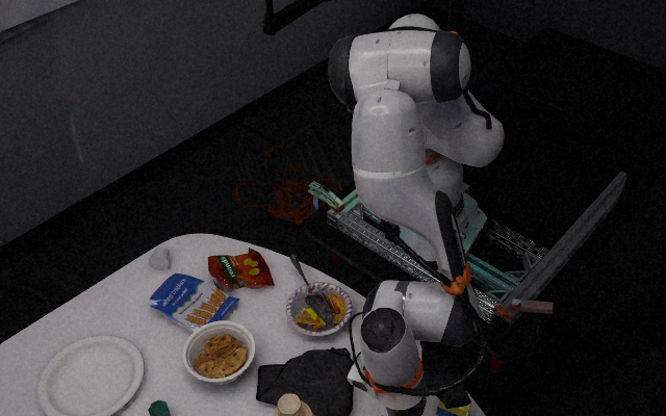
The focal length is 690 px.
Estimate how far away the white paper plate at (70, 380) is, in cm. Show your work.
Physical size ~ 22.5 cm
Edges: (41, 375), (144, 375)
Size in pixels = 144 - 41 = 103 px
Depth = focal length * physical size / size in pixels = 690 * 22.5 / 103 = 150.7 cm
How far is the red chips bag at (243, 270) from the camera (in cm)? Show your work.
Physical size ~ 14.2 cm
Edges: (212, 277), (267, 265)
Size in pixels = sqrt((267 - 212)**2 + (277 - 265)**2) = 56 px
Depth = focal length * physical size / size in pixels = 690 * 14.2 / 56 = 175.0 cm
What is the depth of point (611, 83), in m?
1.95
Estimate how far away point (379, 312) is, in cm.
104.4
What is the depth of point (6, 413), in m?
1.44
